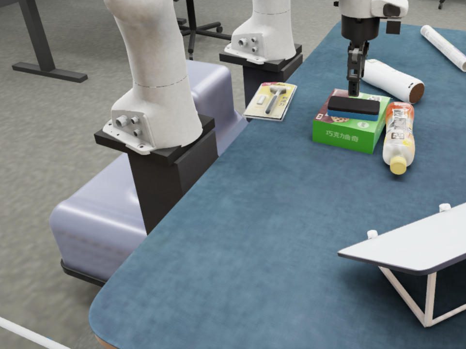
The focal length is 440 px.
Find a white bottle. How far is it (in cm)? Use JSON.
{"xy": [394, 82], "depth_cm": 111.9}
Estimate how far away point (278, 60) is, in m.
1.308
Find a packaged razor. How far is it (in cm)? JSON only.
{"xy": [267, 108], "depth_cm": 106.7}
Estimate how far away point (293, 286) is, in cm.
65.3
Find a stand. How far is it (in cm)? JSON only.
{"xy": [428, 312], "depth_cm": 57.8}
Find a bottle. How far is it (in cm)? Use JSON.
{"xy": [401, 146], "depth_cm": 86.2}
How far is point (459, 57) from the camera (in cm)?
128.5
